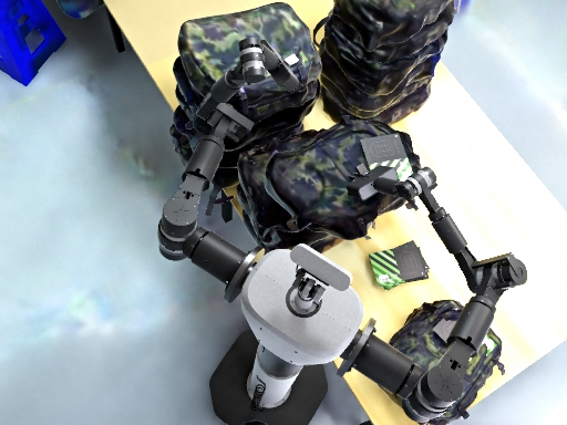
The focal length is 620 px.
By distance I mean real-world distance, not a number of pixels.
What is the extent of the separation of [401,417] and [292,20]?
149.2 cm

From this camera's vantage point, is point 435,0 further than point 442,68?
No

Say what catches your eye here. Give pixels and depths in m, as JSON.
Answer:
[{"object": "black green striped card", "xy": [385, 266], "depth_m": 2.468}, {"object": "stacked backpack", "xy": [398, 69], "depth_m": 2.359}]

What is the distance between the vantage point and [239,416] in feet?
9.561

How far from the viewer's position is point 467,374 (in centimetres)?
222.9

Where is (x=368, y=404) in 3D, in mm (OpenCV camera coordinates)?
(309, 702, 2276)

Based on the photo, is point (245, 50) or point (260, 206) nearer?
point (245, 50)

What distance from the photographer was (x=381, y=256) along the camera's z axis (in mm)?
2483

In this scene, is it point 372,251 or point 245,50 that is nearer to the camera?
point 245,50

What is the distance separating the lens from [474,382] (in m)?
2.223

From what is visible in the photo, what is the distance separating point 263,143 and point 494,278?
3.422 ft

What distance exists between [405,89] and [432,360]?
111.3 cm

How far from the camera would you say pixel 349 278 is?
1418mm

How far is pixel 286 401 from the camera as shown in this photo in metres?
2.958

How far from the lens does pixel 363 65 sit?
91.83 inches

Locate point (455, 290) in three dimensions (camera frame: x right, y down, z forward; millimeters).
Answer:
(684, 310, 2477)

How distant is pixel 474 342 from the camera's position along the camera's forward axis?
5.196 ft

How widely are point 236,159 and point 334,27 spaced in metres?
0.627
